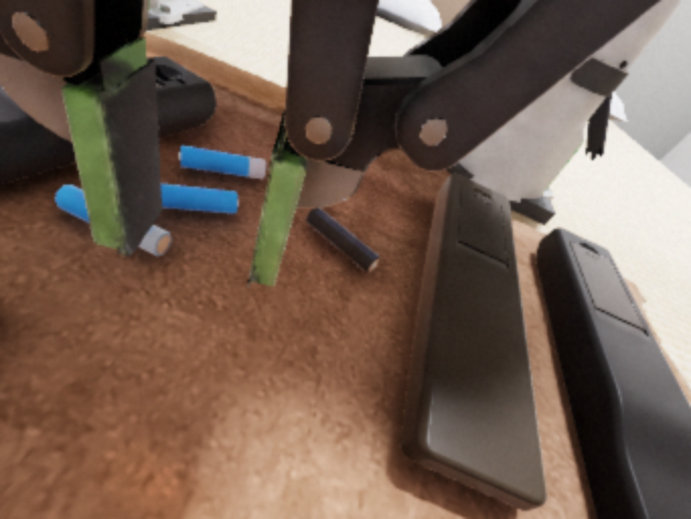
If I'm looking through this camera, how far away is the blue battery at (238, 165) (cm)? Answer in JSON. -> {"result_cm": 18.7}
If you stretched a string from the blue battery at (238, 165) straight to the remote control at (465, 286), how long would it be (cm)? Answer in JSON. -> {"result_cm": 13.2}
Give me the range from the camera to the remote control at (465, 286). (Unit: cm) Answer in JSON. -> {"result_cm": 15.9}
